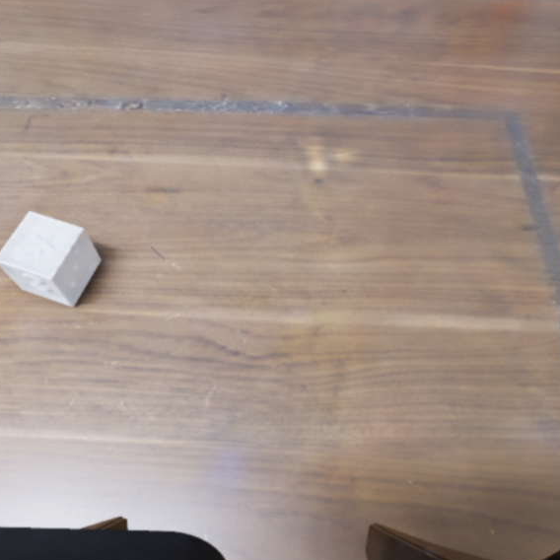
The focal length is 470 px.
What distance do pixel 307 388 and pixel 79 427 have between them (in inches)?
7.22

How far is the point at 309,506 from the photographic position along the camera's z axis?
0.350 metres

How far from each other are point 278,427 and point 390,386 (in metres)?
0.100

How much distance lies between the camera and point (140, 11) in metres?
0.612

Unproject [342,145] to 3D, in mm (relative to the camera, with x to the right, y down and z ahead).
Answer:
(68, -147, 520)

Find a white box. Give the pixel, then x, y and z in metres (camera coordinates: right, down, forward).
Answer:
(65, 255), at (-0.173, -0.019, 0.377)

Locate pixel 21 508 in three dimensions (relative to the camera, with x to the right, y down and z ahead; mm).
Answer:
(-188, 166, 339)

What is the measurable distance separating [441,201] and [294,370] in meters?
0.238

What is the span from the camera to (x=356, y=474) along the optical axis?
0.363m

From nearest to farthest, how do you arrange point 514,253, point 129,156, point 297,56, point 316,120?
point 514,253 < point 129,156 < point 316,120 < point 297,56

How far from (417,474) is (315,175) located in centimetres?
30.0

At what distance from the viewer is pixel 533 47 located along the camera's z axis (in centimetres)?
61.5

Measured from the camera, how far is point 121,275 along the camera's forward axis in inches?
16.98

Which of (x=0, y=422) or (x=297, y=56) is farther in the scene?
(x=297, y=56)

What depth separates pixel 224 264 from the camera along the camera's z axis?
442 mm

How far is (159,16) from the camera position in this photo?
609 mm

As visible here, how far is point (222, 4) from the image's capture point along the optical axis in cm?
62.7

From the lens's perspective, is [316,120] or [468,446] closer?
[468,446]
